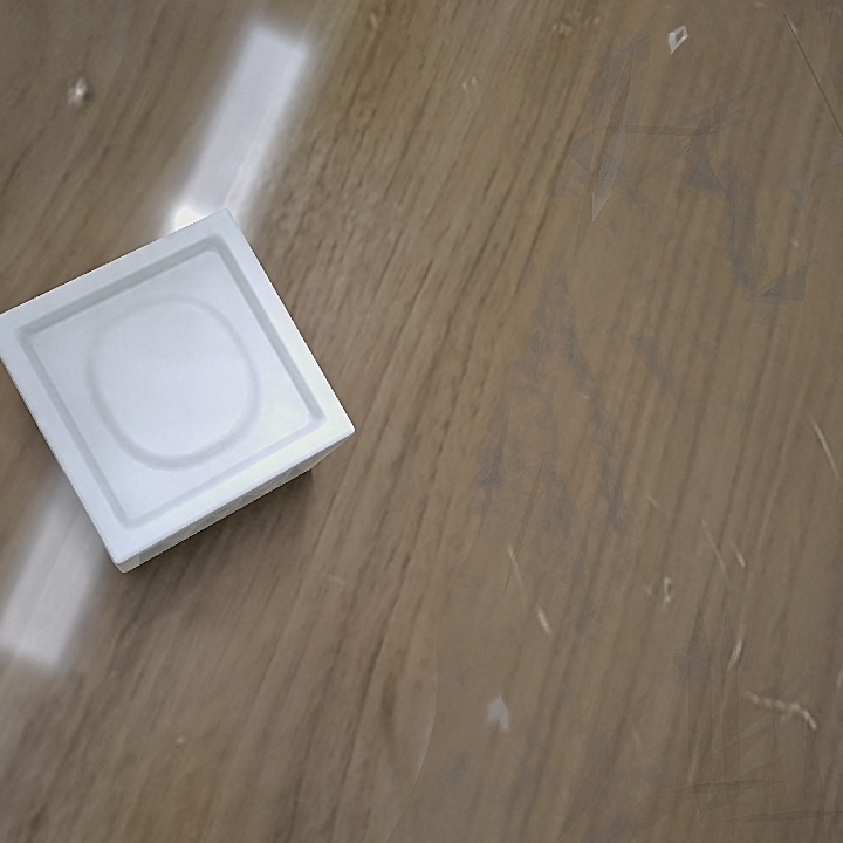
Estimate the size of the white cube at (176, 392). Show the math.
Real size ≈ 5.4 cm
Opposite edges: (106, 264), (240, 508)
Apparent size = sqrt((240 - 106)^2 + (508 - 264)^2) = 278 px
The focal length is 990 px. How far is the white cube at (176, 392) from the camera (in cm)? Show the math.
Depth = focal length * real size / apparent size = 990 * 5.4 / 278 = 19.2 cm
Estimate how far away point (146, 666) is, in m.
0.232
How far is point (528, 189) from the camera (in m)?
0.273
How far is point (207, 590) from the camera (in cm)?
23.8
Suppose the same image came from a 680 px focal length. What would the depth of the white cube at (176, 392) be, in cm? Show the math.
Depth = focal length * real size / apparent size = 680 * 5.4 / 278 = 13.2 cm
